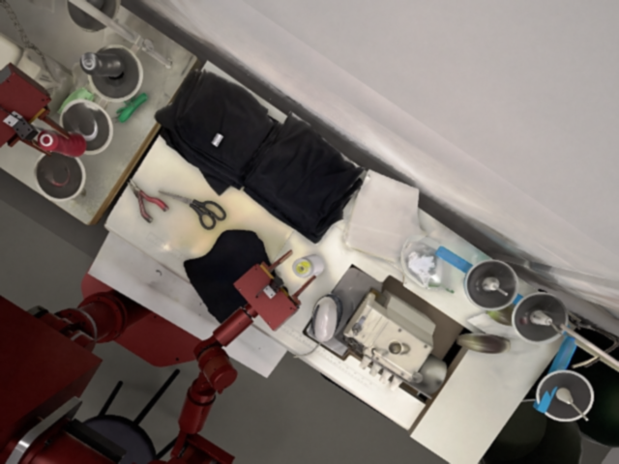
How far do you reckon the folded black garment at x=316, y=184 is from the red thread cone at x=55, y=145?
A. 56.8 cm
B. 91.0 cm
A
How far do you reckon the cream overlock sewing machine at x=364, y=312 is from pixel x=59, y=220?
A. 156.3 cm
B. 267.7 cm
A
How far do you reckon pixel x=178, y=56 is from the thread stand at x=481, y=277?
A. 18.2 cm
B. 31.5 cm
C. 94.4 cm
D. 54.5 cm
C
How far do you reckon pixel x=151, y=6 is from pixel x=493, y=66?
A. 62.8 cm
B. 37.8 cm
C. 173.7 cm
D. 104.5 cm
D
